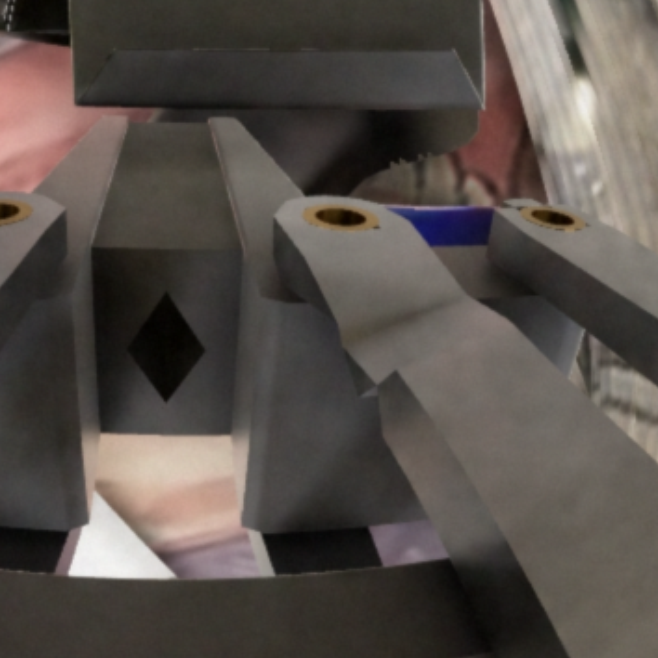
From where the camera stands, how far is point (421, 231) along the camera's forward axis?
0.402ft

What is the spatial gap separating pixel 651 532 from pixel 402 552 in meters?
0.14

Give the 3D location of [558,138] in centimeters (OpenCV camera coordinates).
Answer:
(4.9, -3.7, 12.8)

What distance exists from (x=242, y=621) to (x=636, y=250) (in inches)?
1.64

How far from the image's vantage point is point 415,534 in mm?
153

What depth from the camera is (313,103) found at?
0.259 ft

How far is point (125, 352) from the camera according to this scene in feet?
0.20

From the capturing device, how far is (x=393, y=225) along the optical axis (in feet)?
0.16

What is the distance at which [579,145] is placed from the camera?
0.12m

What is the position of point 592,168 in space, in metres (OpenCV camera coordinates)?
(0.054, -0.029, 0.123)

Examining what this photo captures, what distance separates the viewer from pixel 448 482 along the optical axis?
2.7cm

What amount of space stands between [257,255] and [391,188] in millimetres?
91

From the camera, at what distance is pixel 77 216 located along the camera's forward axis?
0.190ft

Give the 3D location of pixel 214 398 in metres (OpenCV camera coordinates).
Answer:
(-0.011, 0.007, 0.065)

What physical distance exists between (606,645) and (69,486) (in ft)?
0.15

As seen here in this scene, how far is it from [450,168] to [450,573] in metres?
0.12

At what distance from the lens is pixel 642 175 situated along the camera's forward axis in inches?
4.39
